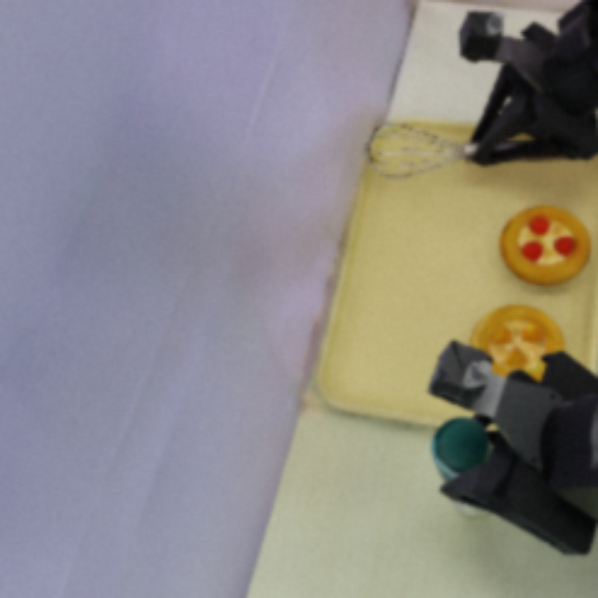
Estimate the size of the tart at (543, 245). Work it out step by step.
True size: about 7.3 cm
Edges: (499, 245), (590, 245)
Size in the image = 590 - 499 = 91 px
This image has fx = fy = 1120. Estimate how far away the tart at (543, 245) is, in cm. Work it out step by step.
Distance from the camera = focal length * true size / size in the image = 1120 * 7.3 / 91 = 89.8 cm
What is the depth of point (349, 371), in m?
0.90
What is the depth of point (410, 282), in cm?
93.5
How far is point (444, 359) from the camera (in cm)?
59.0
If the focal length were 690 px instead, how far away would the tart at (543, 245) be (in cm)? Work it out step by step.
Distance from the camera = focal length * true size / size in the image = 690 * 7.3 / 91 = 55.4 cm
